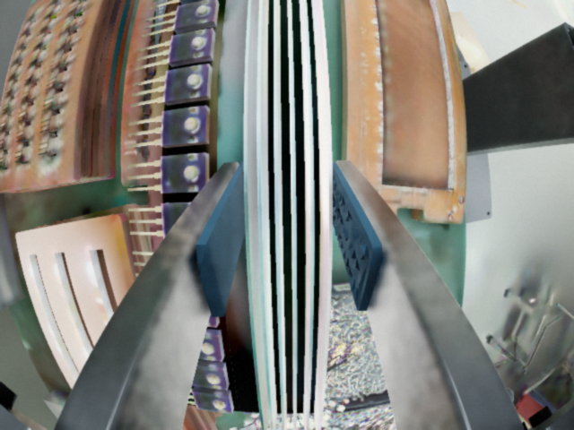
At what distance from the camera does pixel (82, 308) appear?

196 mm

Not the pixel distance, the real one: how far is pixel (525, 50) from pixel (343, 354)?

457 mm

how far away is pixel (343, 354) from the camera in this shot

248 mm

What's the straight distance from pixel (204, 47) over to pixel (394, 7)?

255 mm

What's the depth to pixel (525, 50)?

186 mm

If you measured straight from pixel (213, 4) to pixel (395, 281) with a ruler, what would you get?

135 mm

Depth comparison between pixel (204, 47) and pixel (395, 281): which is farther?

Pixel (204, 47)

Let me know the depth of pixel (394, 7).

209 mm

